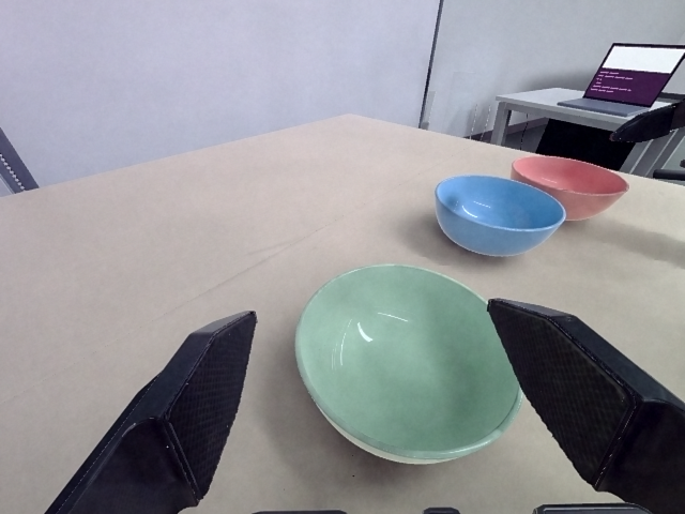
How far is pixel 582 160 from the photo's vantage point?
1411 millimetres

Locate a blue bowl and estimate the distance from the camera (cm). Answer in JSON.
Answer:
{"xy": [499, 230], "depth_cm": 27.7}

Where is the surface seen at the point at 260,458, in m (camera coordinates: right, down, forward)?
(-0.049, 0.121, 0.174)

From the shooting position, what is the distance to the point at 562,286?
29.8cm

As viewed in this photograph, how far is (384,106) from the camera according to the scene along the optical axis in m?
1.25

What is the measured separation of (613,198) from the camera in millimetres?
343

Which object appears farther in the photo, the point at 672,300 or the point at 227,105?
the point at 227,105

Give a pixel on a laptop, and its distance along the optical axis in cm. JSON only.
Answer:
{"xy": [644, 77], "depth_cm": 123.8}

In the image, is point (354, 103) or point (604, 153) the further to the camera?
point (604, 153)

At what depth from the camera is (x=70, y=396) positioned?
0.20 metres

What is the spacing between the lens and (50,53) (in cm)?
50.4

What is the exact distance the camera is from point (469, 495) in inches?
6.38

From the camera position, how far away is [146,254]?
32.8 cm

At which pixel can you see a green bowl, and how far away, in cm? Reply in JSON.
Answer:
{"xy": [441, 343], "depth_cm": 22.5}

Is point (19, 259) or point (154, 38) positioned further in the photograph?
point (154, 38)

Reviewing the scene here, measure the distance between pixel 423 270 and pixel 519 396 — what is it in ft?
0.33

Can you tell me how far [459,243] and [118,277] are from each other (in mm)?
360

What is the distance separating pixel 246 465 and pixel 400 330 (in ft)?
0.46

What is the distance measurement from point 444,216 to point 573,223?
220 mm

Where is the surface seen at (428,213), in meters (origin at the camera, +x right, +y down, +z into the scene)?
(0.122, -0.061, 0.412)
